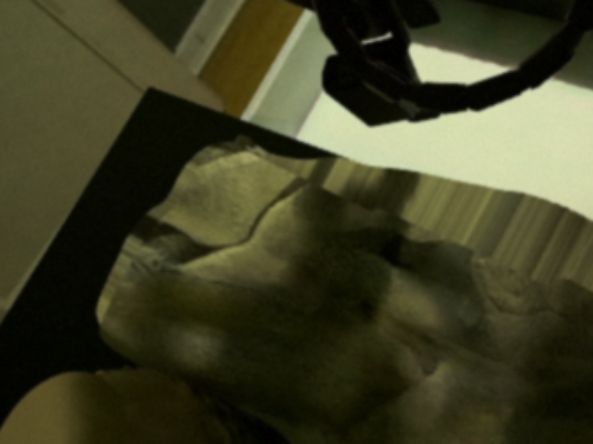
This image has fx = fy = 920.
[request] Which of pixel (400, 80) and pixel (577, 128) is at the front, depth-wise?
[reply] Looks like pixel (400, 80).
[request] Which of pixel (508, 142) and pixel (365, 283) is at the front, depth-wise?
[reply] Looks like pixel (365, 283).
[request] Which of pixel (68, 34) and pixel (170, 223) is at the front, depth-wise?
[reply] Looks like pixel (170, 223).
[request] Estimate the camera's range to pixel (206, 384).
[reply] I'd estimate 59.2 centimeters.
